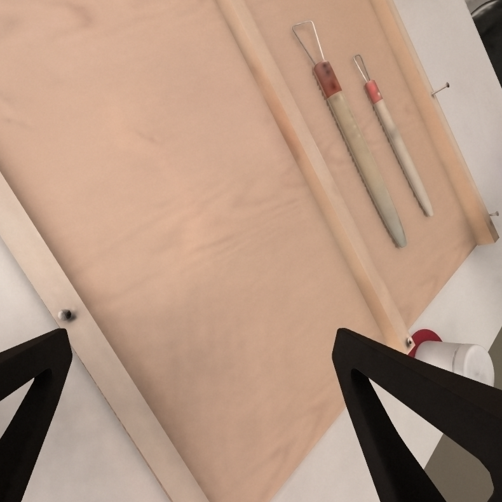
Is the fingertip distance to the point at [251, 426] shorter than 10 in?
Yes.
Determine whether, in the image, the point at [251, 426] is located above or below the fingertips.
Below.
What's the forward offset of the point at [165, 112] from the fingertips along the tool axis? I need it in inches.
8.2 in.
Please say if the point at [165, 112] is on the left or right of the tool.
Left.
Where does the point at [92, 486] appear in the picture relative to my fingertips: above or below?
Below.
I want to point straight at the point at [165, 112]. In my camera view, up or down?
Up.
